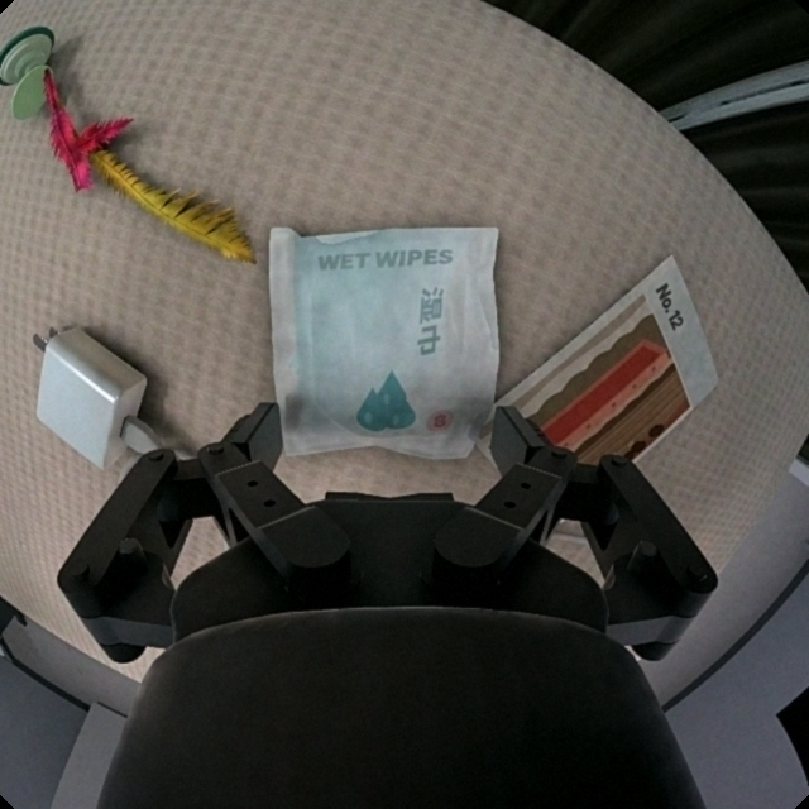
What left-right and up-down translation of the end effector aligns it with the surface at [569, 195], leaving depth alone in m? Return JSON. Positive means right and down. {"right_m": 0.079, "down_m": -0.096}
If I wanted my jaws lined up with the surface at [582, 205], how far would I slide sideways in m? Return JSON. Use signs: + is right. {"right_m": 0.085}
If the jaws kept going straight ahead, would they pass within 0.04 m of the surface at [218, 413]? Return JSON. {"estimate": false}
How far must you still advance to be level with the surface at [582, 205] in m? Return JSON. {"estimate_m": 0.017}
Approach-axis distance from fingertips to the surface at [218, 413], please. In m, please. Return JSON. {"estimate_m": 0.017}
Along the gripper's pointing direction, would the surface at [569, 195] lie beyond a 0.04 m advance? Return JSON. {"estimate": false}
